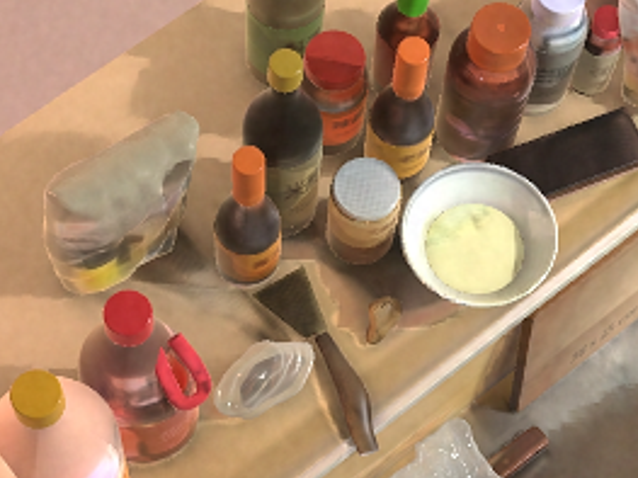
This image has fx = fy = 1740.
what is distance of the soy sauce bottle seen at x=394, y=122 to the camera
1.81 m.

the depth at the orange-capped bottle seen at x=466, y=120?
1.85 m.

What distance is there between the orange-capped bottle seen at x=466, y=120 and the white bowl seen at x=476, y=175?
0.06 m.

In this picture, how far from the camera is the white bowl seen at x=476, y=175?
1.86 m.

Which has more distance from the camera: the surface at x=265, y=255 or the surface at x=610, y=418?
The surface at x=610, y=418.

